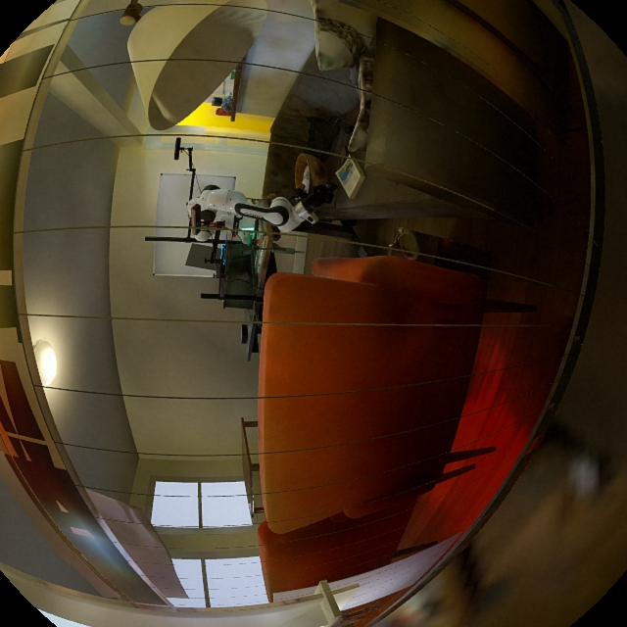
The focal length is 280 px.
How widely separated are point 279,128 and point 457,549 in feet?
9.02

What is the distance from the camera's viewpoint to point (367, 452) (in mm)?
569

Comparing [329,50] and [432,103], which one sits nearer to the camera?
[329,50]

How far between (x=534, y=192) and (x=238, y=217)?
1558 mm

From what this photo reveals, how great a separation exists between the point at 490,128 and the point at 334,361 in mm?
696

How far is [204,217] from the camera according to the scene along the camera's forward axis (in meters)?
1.27

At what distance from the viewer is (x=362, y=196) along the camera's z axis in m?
1.08

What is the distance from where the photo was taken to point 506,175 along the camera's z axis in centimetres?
55.7

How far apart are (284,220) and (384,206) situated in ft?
1.53

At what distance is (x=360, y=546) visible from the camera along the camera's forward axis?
0.77 meters

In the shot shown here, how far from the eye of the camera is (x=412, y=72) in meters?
0.41

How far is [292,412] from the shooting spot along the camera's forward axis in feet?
1.45

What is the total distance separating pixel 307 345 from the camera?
1.410 ft

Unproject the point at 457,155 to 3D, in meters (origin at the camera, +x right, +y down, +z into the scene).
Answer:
(0.319, -0.352, 0.495)

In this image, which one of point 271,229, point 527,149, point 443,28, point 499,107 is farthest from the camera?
point 271,229

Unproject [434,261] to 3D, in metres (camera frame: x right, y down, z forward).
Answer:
(0.416, -0.180, 0.887)

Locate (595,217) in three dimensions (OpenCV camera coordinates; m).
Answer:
(0.764, -0.259, 0.446)

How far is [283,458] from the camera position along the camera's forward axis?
452 millimetres

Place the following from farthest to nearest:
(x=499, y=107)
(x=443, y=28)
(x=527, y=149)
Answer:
(x=527, y=149), (x=499, y=107), (x=443, y=28)

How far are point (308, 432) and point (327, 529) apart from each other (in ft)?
1.58

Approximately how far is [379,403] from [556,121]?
3.399 feet

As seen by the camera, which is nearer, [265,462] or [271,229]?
[265,462]

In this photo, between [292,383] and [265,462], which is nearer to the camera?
[292,383]
